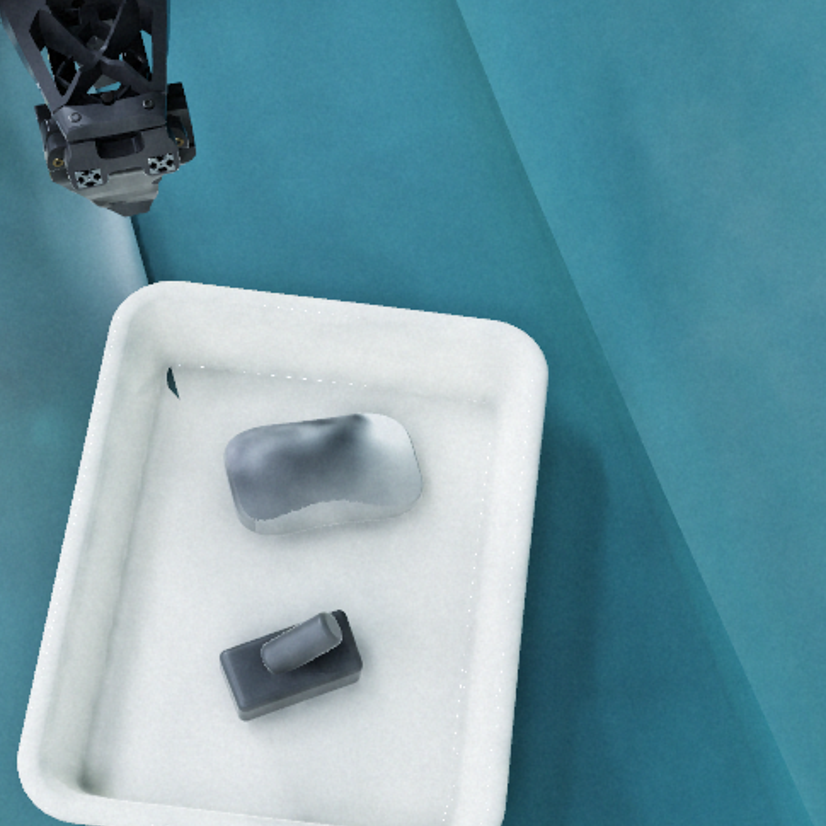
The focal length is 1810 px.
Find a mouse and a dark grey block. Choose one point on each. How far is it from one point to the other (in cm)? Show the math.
Mouse: pixel (280, 481), depth ≈ 89.7 cm
Dark grey block: pixel (312, 656), depth ≈ 86.3 cm
Offset across the image ≈ 8.8 cm
Depth offset = 89.7 - 86.3 = 3.4 cm
Distance = √(offset across the image² + depth offset²) = √(8.8² + 3.4²) = 9.4 cm
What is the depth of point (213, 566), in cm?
91.0
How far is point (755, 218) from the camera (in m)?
0.78
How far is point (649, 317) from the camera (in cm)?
92.4
